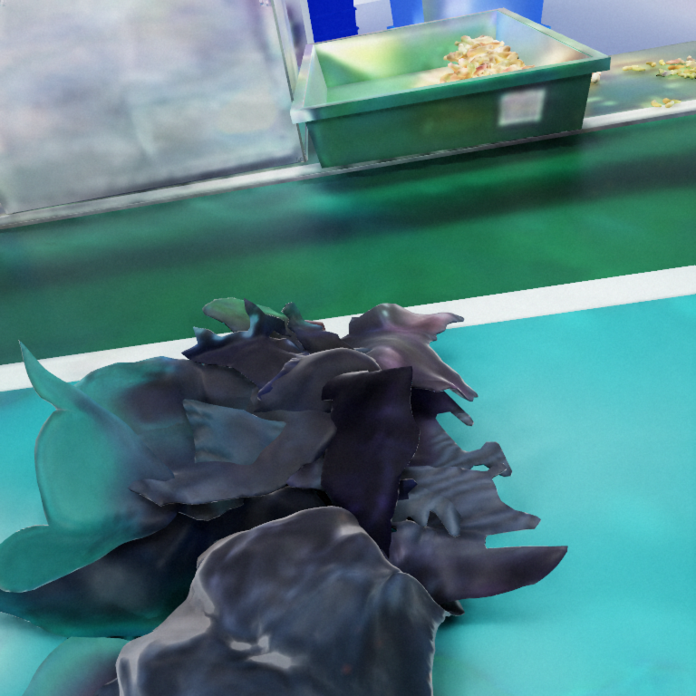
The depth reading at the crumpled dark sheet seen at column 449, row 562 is 0.270 m.
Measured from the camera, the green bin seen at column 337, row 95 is 1.160 m away.
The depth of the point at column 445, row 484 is 0.287 m.
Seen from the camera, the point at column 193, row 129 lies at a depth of 0.828 m.
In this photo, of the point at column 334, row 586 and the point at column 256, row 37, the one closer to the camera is the point at column 334, row 586.
